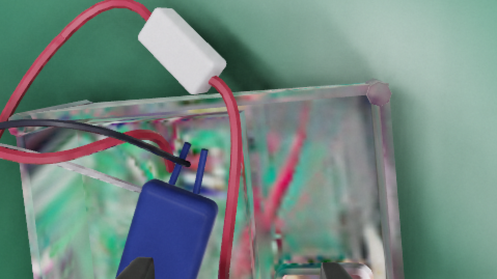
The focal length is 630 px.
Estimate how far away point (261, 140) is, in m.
0.149
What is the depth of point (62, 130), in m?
0.144
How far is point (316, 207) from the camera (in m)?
0.147
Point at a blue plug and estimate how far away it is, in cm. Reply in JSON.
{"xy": [175, 223], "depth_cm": 13.7}
